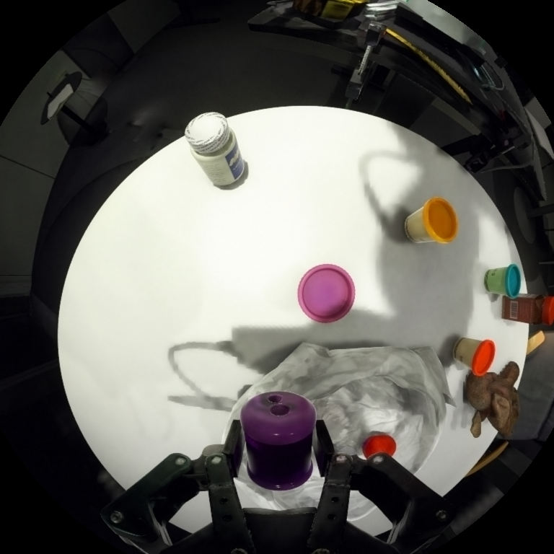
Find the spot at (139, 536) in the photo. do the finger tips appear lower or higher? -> higher
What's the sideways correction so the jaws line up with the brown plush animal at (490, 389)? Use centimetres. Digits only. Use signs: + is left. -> -36.2
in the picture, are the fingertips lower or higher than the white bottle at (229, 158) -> lower
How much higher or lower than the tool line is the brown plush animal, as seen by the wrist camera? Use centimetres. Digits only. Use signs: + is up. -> -8.4
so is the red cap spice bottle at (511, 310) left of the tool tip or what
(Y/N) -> N
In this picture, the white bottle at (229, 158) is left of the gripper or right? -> left
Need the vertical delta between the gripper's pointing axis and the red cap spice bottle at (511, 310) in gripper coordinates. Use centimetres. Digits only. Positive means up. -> 5.0
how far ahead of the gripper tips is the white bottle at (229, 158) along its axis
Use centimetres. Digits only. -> 5.7
